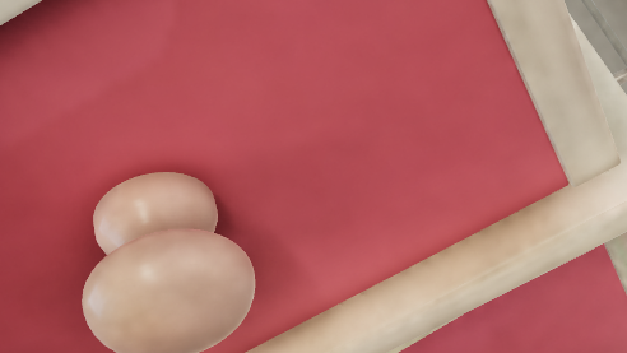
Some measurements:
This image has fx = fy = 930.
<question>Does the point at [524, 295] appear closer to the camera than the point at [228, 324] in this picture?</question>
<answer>No</answer>
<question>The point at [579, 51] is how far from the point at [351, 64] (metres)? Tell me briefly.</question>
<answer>roughly 0.036 meters</answer>
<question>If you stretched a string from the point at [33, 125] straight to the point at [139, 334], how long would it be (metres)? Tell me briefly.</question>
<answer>About 0.031 meters apart.</answer>
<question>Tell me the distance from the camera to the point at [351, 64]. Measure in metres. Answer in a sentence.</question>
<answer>It's roughly 0.129 meters from the lens.</answer>
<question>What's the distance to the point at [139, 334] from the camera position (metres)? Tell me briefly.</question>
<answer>About 0.124 meters from the camera.</answer>
